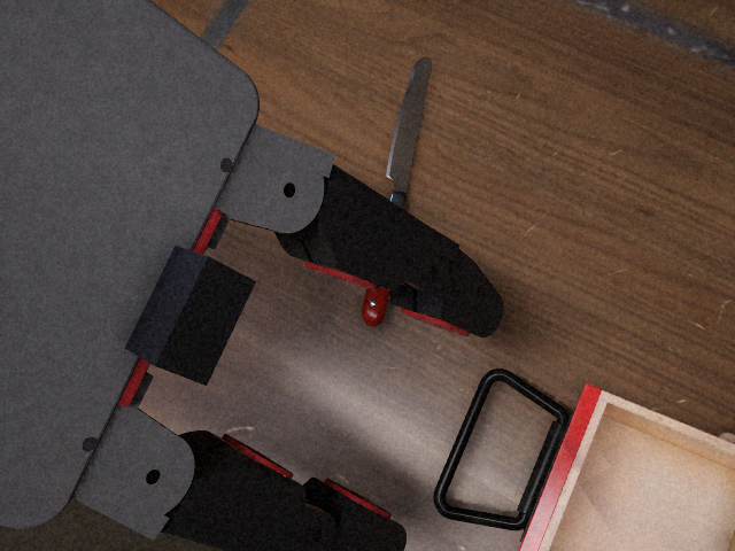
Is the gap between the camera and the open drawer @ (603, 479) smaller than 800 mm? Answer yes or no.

yes

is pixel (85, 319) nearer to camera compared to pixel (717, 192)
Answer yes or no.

yes

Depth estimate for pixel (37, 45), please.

roughly 237 mm

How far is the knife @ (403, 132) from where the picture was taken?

roughly 594 mm

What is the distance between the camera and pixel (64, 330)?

roughly 259 mm

